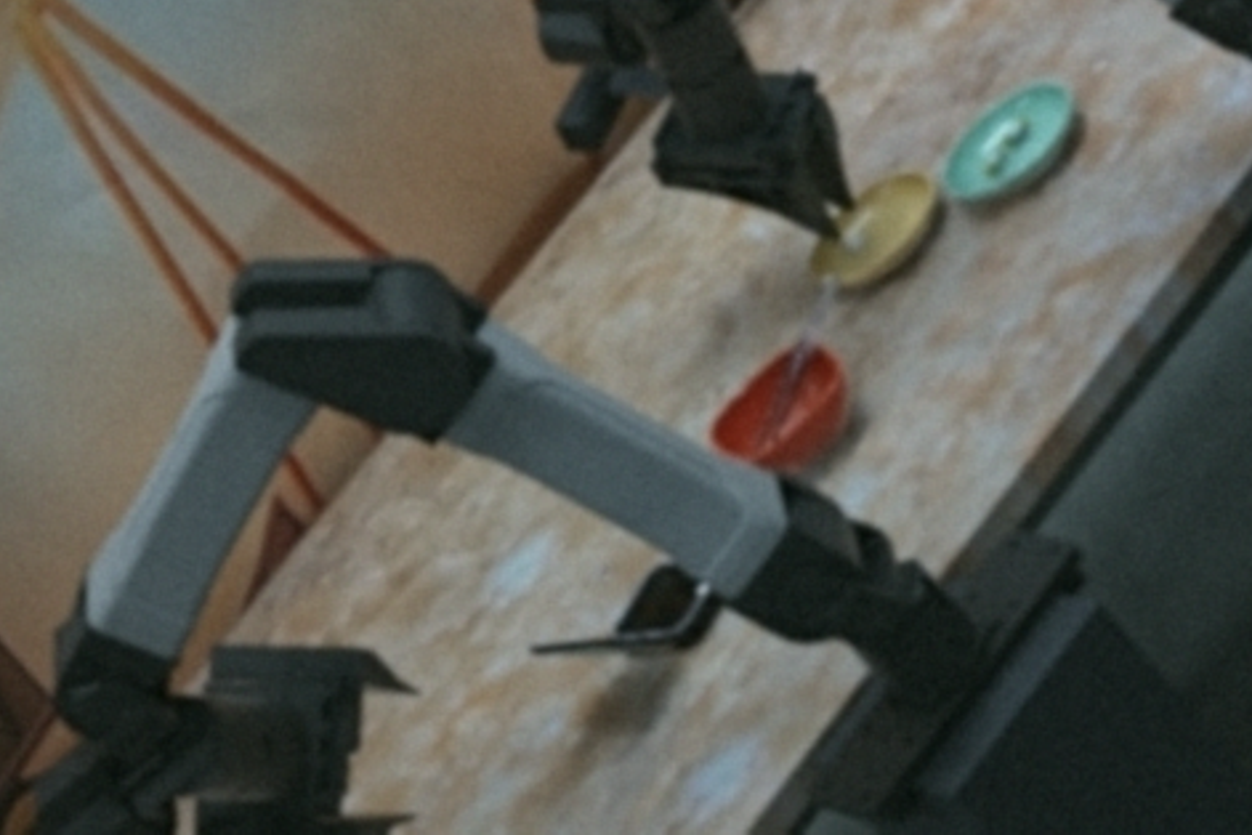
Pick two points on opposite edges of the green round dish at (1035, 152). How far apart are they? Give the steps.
Actual size: about 9.7 cm
Edge pixels: (958, 196), (1065, 89)
Size in the image = sqrt((1065 - 958)^2 + (196 - 89)^2) = 151 px
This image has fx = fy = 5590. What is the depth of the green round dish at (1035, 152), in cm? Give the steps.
Distance from the camera = focal length * actual size / size in the image = 5590 * 9.7 / 151 = 359.1 cm
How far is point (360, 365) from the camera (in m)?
2.97
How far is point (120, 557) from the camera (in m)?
3.03
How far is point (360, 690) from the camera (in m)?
3.17
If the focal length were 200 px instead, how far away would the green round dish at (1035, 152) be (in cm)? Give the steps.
Distance from the camera = focal length * actual size / size in the image = 200 * 9.7 / 151 = 12.8 cm
